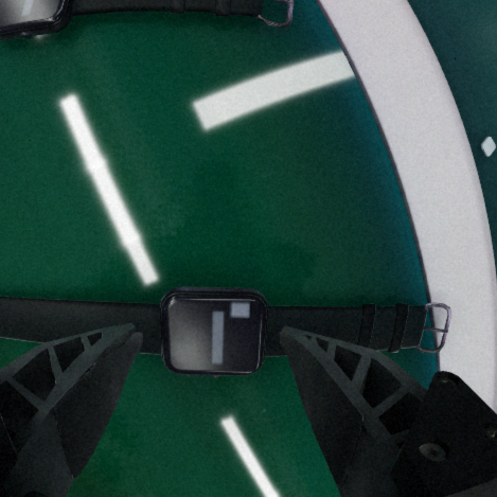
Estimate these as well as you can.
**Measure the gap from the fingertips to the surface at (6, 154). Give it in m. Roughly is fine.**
About 0.12 meters.

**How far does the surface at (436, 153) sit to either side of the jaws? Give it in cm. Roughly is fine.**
9 centimeters to the right to line up with the surface at (436, 153).

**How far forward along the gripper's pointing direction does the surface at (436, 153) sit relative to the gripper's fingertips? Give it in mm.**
That'd be 13 millimeters.

